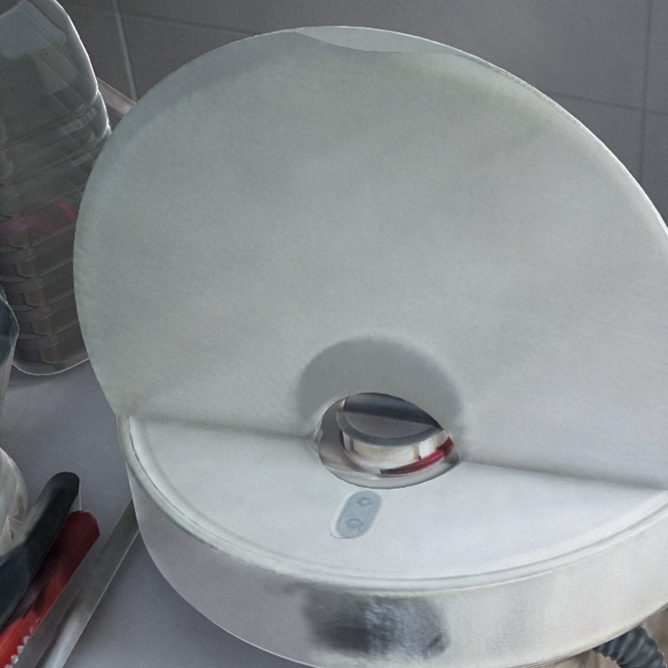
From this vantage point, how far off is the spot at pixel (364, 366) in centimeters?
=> 86.8
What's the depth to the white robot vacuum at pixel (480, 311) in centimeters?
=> 82.7
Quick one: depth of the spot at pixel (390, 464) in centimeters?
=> 87.6
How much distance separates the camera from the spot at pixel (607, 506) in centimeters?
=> 83.6
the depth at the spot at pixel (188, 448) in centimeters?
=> 91.3
